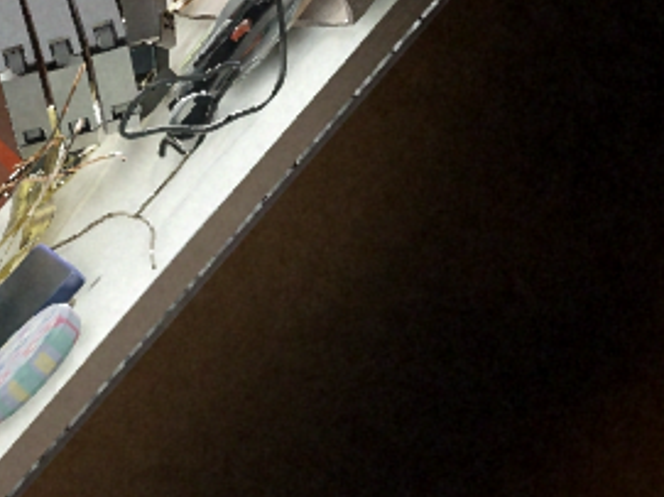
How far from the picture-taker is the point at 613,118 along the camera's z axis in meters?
2.157

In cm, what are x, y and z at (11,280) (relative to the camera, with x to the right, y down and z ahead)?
(-21.9, 2.2, 232.6)

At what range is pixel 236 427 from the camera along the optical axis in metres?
2.082

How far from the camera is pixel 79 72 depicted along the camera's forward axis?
7.614ft

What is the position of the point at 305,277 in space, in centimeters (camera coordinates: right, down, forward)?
(-1.6, 1.8, 209.4)

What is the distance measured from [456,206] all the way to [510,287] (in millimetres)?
62

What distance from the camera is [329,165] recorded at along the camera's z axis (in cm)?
209.8

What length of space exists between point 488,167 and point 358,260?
10.2 cm

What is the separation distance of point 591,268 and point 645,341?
0.059 m

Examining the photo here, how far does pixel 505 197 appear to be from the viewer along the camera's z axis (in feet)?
7.004

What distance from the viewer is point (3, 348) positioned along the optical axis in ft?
7.059

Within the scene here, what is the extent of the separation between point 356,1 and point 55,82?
318 millimetres

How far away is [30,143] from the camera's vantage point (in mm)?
2391

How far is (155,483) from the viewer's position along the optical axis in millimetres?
2066

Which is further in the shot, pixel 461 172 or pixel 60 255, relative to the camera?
pixel 60 255
